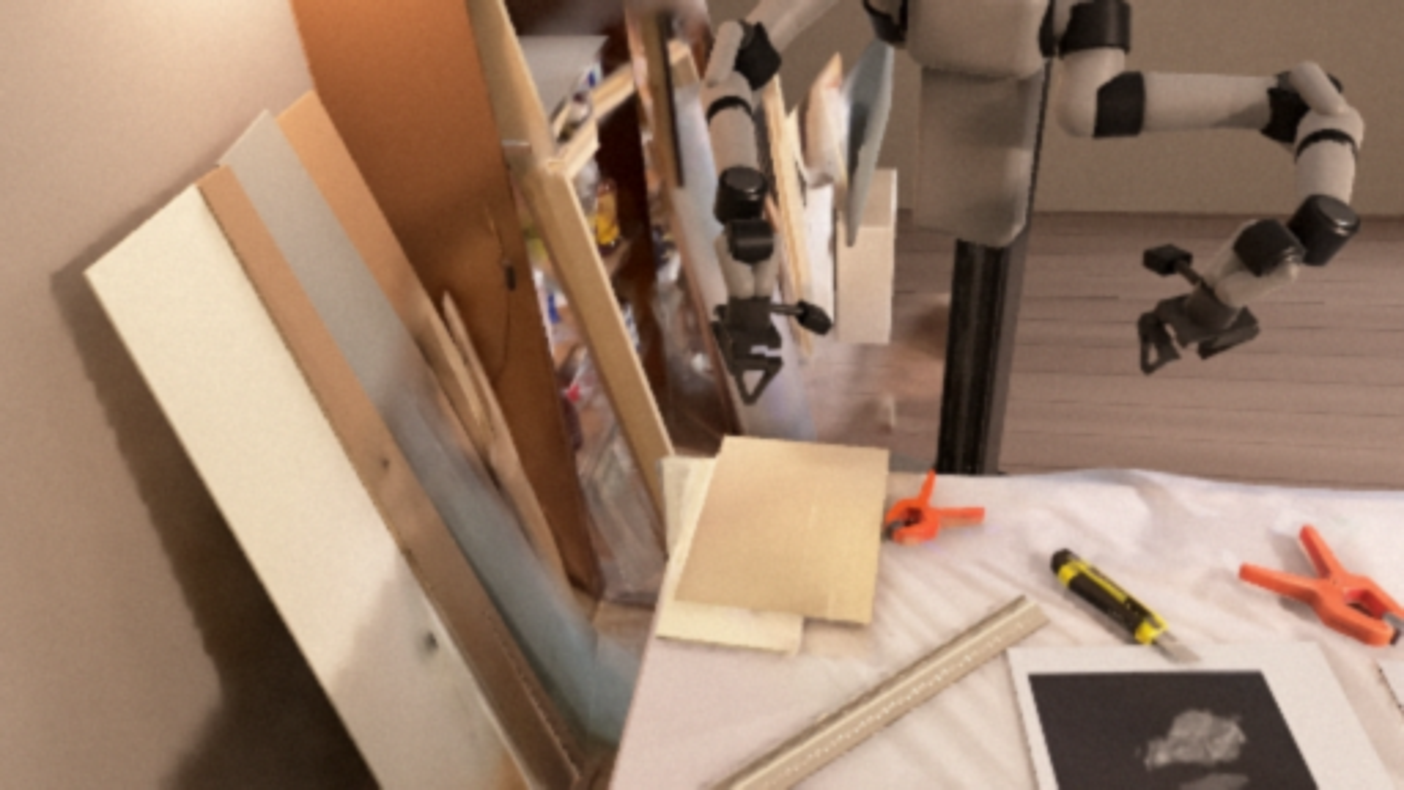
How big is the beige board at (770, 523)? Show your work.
Real size ≈ 21.0 cm
Edges: (699, 515), (879, 536)
Size in pixels = √((879 − 699)² + (536 − 515)²) = 181 px
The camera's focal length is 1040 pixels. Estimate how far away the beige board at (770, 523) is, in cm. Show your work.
Distance = focal length × real size / size in pixels = 1040 × 21.0 / 181 = 120.7 cm
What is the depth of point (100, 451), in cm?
127.3
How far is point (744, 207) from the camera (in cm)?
128.1
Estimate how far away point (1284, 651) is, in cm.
102.1
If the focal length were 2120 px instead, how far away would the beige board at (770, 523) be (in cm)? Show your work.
Distance = focal length × real size / size in pixels = 2120 × 21.0 / 181 = 246.0 cm
